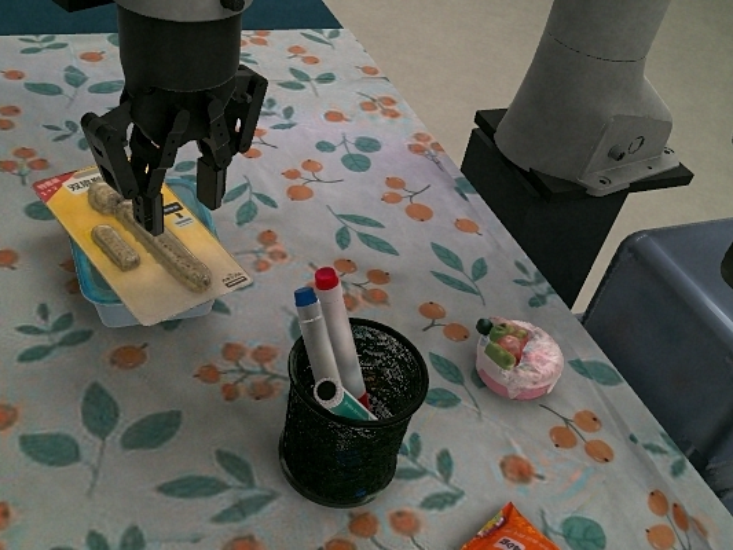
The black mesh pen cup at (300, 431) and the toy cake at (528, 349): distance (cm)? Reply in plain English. The actual distance between the black mesh pen cup at (300, 431) and the toy cake at (528, 349) is close to 22.0 centimeters.
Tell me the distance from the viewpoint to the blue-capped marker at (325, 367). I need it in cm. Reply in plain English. From the lens, the blue-capped marker at (325, 367) is about 48.7 centimeters away.
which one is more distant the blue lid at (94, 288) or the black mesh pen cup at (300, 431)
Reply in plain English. Measured from the camera, the farther of the blue lid at (94, 288) and the black mesh pen cup at (300, 431) is the blue lid.
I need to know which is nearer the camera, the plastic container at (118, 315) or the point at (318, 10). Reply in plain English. Between the plastic container at (118, 315) and the point at (318, 10), the lens is nearest to the plastic container at (118, 315).
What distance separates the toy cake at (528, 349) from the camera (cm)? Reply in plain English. Measured from the camera, the toy cake at (528, 349) is 61.5 centimeters away.
